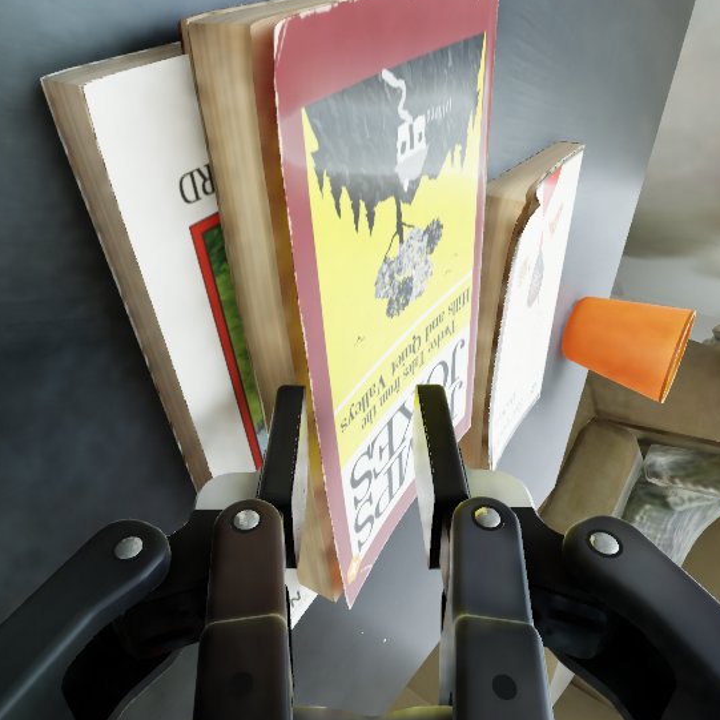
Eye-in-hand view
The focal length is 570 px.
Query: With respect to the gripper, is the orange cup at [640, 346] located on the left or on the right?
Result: Right
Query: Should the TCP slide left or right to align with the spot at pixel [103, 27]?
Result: Left
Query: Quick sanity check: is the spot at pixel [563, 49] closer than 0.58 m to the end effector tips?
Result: Yes
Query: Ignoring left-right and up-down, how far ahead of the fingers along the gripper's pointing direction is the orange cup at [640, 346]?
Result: 24.9 cm
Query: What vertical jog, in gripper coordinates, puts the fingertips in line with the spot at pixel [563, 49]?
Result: Up 6.9 cm
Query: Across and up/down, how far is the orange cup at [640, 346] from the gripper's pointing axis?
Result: Right 21.6 cm, then down 13.7 cm
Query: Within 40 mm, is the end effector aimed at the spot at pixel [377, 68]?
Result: No
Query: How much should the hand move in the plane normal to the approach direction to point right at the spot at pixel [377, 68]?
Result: Right 0.3 cm, then up 7.8 cm
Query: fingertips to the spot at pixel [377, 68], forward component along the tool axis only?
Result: 2.6 cm
